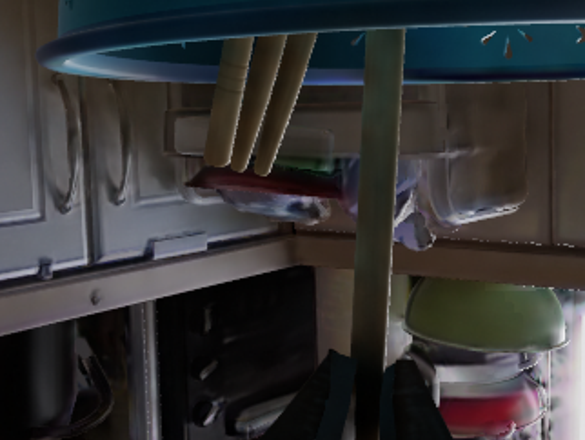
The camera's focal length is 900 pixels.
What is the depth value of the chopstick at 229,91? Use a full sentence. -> In camera coordinates, the chopstick at 229,91 has a depth of 7.1 inches.
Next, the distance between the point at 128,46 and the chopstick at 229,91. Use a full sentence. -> Taking depth into account, the point at 128,46 and the chopstick at 229,91 are 3.3 inches apart.
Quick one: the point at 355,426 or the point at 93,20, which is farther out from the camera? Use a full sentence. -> Given the point at 93,20 and the point at 355,426, the farther one from the lens is the point at 355,426.
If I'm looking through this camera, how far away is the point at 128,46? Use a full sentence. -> The distance between the camera and the point at 128,46 comes out to 3.8 inches.
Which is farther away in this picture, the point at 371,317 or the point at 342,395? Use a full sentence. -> Between the point at 371,317 and the point at 342,395, the one lying at greater depth is the point at 371,317.
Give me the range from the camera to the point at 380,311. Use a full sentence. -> Relative to the camera, the point at 380,311 sits at a depth of 5.4 inches.
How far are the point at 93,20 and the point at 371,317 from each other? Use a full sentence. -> The Euclidean distance from the point at 93,20 to the point at 371,317 measures 2.4 inches.
